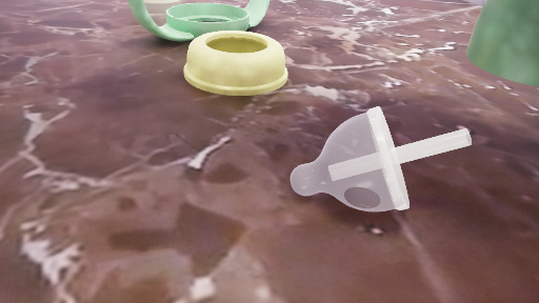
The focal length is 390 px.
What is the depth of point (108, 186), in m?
0.14
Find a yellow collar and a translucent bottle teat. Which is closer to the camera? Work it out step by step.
Yellow collar: pixel (235, 71), depth ≈ 21.1 cm
Translucent bottle teat: pixel (348, 158), depth ≈ 12.6 cm
Comparison: 12.6 < 21.1
Closer: translucent bottle teat
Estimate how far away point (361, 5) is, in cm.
43.2
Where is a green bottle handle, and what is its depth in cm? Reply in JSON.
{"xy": [236, 18], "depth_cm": 32.6}
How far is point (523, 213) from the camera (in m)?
0.15
